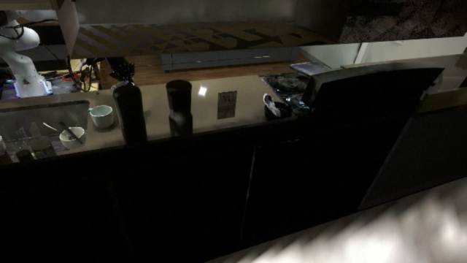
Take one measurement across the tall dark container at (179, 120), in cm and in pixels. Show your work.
Real span ≈ 8.5 cm
Opposite edges: (169, 108), (191, 107)
Apparent span = √((191 − 169)² + (108 − 107)²) = 22 px
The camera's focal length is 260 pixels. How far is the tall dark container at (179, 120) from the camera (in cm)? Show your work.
Distance = focal length × real span ÷ apparent span = 260 × 8.5 ÷ 22 = 100.5 cm
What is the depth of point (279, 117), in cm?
128.2
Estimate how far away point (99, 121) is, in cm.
114.5
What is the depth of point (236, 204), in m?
1.430
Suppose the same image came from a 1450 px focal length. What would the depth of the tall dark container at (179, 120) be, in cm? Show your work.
Distance = focal length × real span ÷ apparent span = 1450 × 8.5 ÷ 22 = 560.2 cm
